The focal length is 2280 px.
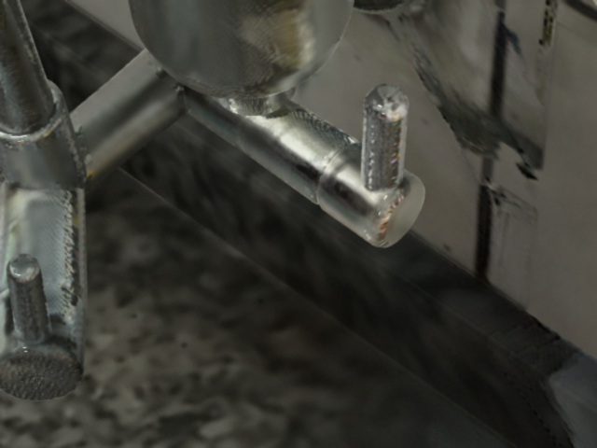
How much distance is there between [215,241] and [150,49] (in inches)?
9.91

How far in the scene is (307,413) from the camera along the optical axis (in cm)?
79.3

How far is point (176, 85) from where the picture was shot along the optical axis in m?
0.645

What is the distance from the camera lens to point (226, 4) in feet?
1.837

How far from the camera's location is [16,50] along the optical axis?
0.575m

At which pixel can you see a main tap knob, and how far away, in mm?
(28, 345), 588 mm

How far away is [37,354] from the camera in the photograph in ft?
1.929

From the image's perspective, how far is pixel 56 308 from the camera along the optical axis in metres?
0.596

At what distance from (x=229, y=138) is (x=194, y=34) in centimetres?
7.4

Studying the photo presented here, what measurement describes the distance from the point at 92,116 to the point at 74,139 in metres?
0.021

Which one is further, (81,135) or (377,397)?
(377,397)

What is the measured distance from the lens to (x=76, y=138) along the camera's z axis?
2.032 ft

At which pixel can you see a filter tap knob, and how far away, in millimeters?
[377,174], 607 millimeters

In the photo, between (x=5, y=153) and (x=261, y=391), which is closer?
(x=5, y=153)

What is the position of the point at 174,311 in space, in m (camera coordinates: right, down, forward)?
(-0.045, 0.031, 0.821)

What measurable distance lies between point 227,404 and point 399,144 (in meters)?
0.221

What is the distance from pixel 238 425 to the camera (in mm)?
791

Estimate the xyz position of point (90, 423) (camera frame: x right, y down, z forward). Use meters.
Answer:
(-0.072, 0.069, 0.793)

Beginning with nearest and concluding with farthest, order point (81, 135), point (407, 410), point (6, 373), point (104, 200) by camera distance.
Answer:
1. point (6, 373)
2. point (81, 135)
3. point (407, 410)
4. point (104, 200)
